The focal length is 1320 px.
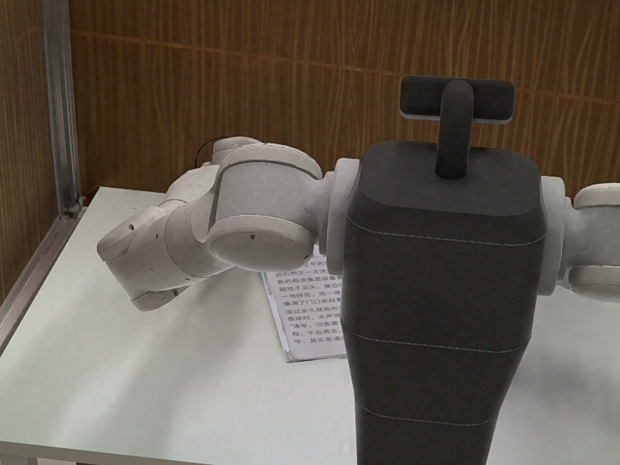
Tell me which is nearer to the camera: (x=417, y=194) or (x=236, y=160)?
(x=417, y=194)

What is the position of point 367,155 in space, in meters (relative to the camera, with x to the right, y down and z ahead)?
(0.063, -0.084, 1.437)

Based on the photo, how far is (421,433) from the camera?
149.8 centimetres

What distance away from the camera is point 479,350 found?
1415mm

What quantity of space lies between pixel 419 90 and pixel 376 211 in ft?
0.525

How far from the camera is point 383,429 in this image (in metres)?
1.502

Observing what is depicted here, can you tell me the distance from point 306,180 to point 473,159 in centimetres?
18.3

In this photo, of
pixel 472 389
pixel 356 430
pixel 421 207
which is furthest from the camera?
pixel 356 430

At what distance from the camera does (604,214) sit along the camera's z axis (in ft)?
4.612

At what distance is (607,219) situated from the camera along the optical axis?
4.603 feet

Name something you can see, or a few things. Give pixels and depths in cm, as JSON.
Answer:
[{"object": "white printed paper document", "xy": [272, 305], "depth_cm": 209.9}]

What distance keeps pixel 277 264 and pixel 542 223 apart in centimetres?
29.7

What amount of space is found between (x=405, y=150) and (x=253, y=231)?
7.40 inches

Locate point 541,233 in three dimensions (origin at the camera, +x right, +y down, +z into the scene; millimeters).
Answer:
(238, 1, 1357)

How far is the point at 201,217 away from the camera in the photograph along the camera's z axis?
4.988 feet

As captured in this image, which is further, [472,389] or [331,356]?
[331,356]

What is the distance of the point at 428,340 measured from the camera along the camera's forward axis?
1416 millimetres

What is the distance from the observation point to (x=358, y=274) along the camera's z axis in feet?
4.573
